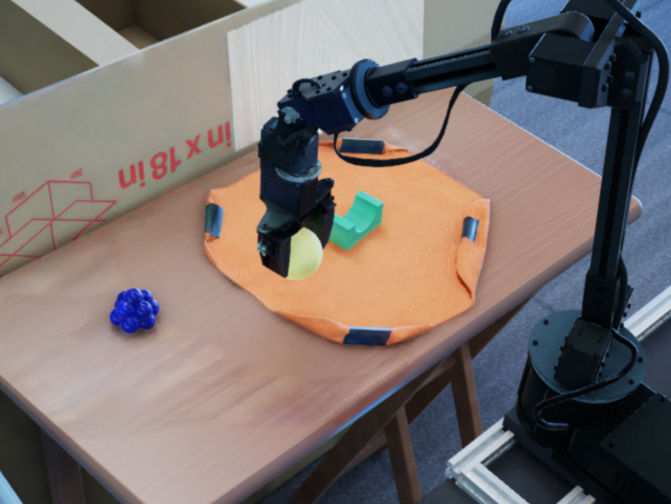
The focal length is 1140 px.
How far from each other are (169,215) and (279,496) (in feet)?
2.396

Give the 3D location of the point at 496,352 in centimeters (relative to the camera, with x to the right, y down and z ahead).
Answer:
(29.0, 18.2, 206.3)

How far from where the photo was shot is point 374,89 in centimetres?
89.3

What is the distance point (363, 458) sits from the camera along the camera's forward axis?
68.59 inches

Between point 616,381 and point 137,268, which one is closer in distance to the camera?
point 616,381

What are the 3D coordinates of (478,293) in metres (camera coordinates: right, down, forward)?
(0.143, 0.042, 1.152)

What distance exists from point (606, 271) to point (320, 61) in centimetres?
54.4

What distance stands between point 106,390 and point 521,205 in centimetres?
50.5

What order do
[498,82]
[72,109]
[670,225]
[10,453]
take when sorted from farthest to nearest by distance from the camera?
[498,82] > [670,225] > [10,453] > [72,109]

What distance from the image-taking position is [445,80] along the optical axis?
859 millimetres

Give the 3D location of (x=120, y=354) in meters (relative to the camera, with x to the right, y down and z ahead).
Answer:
(-0.199, 0.095, 1.058)

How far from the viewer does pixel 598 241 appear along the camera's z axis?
2.873ft

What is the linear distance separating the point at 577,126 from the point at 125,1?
1284 millimetres

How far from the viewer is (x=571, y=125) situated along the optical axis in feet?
8.575

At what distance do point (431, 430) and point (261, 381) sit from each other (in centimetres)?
92.1

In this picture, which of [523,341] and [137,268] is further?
[523,341]

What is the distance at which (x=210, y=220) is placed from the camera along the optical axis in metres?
1.189

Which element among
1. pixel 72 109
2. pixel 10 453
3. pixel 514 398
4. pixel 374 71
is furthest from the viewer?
pixel 514 398

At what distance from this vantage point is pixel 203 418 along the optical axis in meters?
1.009

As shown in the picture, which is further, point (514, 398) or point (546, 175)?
point (514, 398)

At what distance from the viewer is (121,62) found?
112.2cm

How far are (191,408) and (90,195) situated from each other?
10.82 inches

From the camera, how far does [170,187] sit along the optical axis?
1241 mm
